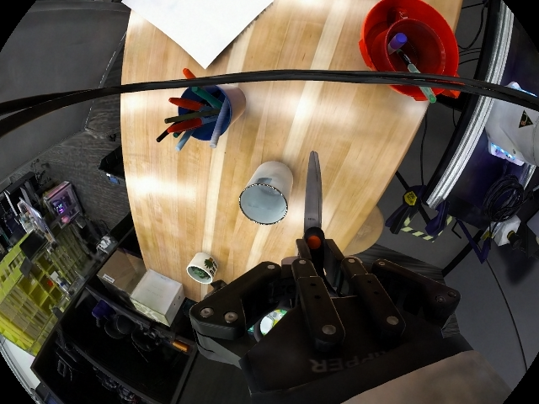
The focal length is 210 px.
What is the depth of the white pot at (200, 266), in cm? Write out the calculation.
Real span ≈ 7.7 cm
Edges: (190, 261), (215, 274)
Apparent span = √((215 − 190)² + (274 − 261)²) = 28 px
Distance = focal length × real span / apparent span = 210 × 7.7 / 28 = 57.8 cm
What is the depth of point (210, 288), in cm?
68.5
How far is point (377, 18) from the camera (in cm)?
19.2
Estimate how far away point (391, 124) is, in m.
0.294
